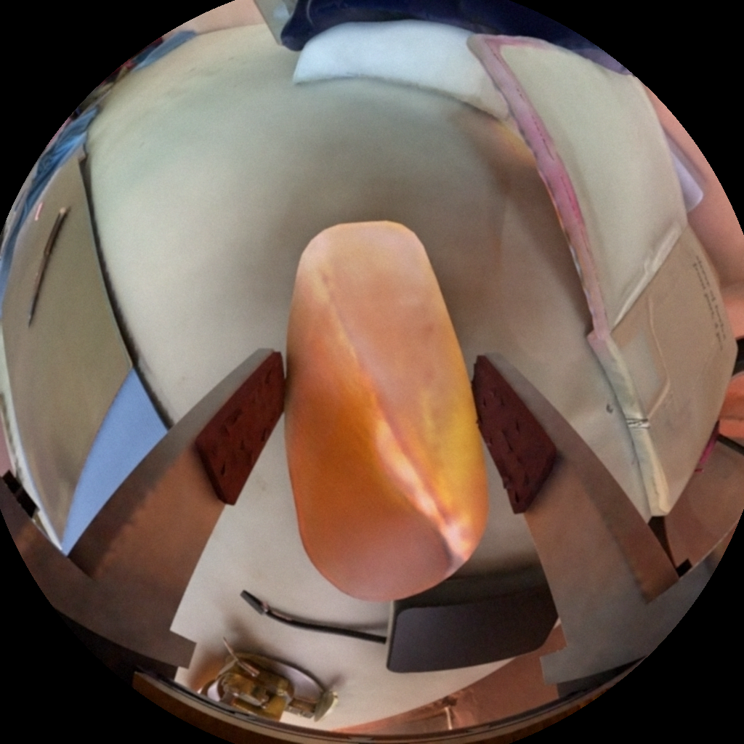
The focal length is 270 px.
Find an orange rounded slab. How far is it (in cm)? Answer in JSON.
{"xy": [375, 503], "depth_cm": 6.6}
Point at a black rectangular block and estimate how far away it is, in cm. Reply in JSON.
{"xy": [484, 608], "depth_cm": 8.6}
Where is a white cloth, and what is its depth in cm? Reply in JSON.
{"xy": [470, 86], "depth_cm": 10.9}
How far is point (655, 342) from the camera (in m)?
0.09
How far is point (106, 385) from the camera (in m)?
0.12
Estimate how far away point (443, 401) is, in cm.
6.8
